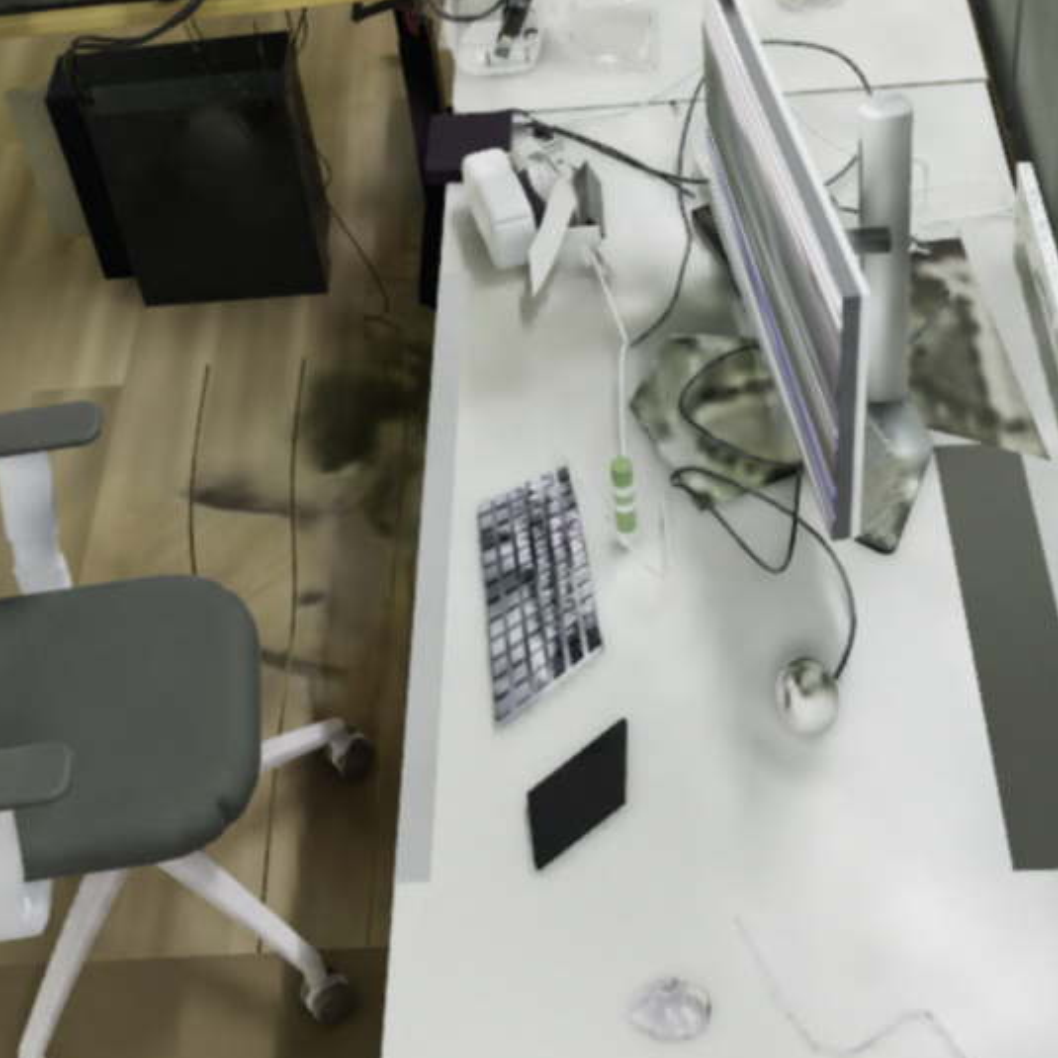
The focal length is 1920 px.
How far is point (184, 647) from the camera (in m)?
2.480
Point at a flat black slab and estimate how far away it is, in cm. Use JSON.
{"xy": [554, 807], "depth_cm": 189.6}
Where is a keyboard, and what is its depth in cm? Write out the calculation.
Pixel: (560, 616)
Endpoints: (484, 600), (593, 591)
Apparent span = √((593 − 484)² + (600 − 591)²) = 109 px
True span ≈ 11.8 cm
Depth = focal length × true span ÷ apparent span = 1920 × 11.8 ÷ 109 = 207.9 cm
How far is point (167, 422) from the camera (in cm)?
341.9
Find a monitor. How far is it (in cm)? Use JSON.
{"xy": [803, 248], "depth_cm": 185.7}
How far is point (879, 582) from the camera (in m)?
2.077
